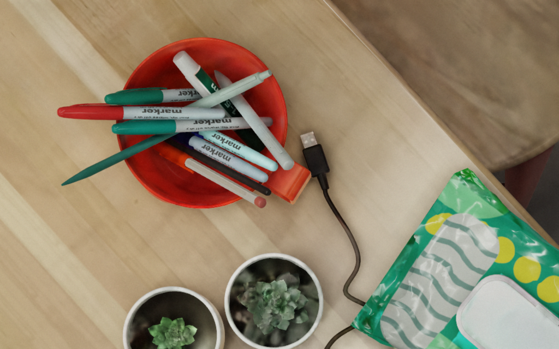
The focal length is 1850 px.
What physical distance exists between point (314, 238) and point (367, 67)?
153 mm

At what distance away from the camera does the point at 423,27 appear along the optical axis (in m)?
1.901

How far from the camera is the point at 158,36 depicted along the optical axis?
1587 millimetres

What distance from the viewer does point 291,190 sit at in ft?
4.914

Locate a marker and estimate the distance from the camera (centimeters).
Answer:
[232,162], 150.1 centimeters

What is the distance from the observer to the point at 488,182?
1566 millimetres

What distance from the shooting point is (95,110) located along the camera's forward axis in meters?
1.480

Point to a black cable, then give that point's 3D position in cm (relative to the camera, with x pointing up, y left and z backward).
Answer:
(319,158), at (1.3, -3.3, -156.3)

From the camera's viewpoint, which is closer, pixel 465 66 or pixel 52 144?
pixel 52 144

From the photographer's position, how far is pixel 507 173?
2145 millimetres

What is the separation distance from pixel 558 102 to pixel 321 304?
494 millimetres

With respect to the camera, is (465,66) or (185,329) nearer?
(185,329)

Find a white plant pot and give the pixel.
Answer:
[262, 286]

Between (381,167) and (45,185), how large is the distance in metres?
0.287

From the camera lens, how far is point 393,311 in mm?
1538

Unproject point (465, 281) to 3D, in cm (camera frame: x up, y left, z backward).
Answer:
(-8.9, -15.5, -153.3)

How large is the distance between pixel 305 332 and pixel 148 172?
18.7cm

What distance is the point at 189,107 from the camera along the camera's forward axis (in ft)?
4.968

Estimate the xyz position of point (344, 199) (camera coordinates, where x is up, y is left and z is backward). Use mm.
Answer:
(-21, -55, -1569)

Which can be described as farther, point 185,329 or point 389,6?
point 389,6
